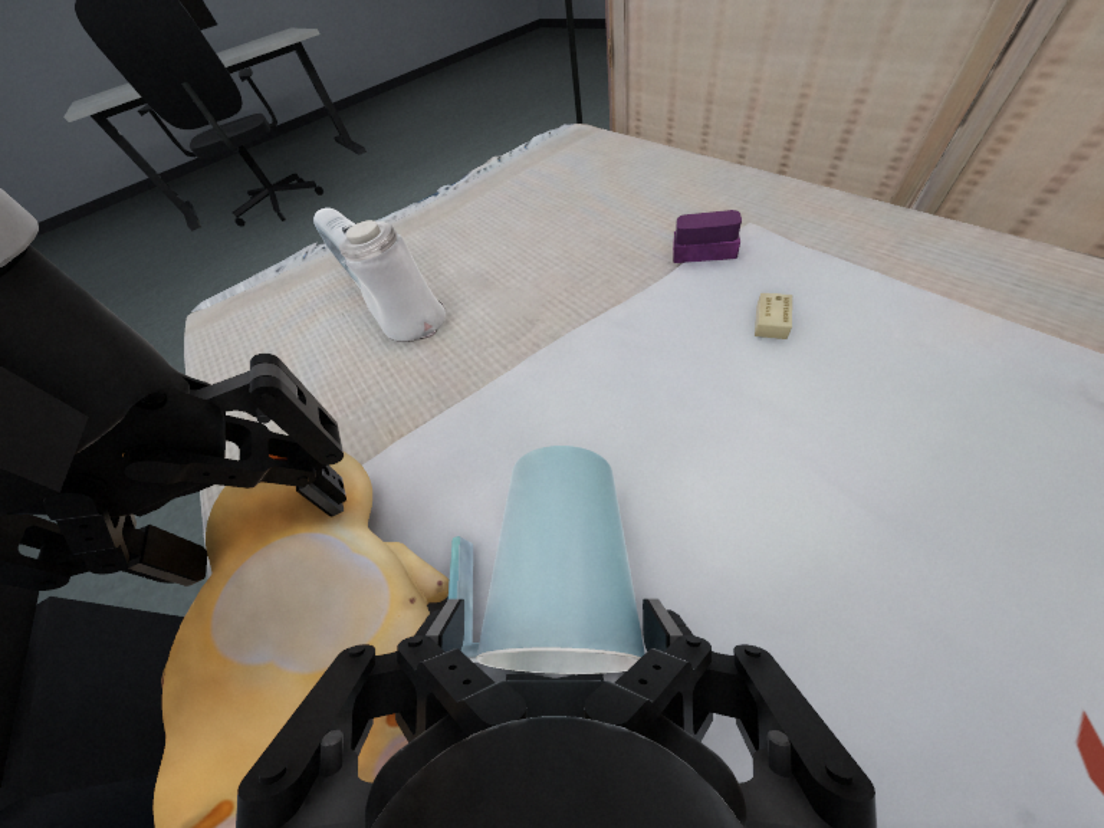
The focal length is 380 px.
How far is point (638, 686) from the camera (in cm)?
10.5
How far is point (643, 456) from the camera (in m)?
0.275
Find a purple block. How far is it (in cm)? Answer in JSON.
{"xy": [700, 246], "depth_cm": 38.0}
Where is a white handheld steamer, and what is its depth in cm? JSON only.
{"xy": [373, 272], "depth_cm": 34.6}
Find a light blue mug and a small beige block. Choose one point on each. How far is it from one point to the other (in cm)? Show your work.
Light blue mug: at (538, 620), depth ~ 15.5 cm
Small beige block: at (774, 325), depth ~ 30.7 cm
Difference in the image plane ~ 24.4 cm
Depth difference = 30.7 - 15.5 = 15.2 cm
Distance = sqrt(difference in the image plane**2 + depth difference**2) = sqrt(24.4**2 + 15.2**2) = 28.7 cm
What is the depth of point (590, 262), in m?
0.431
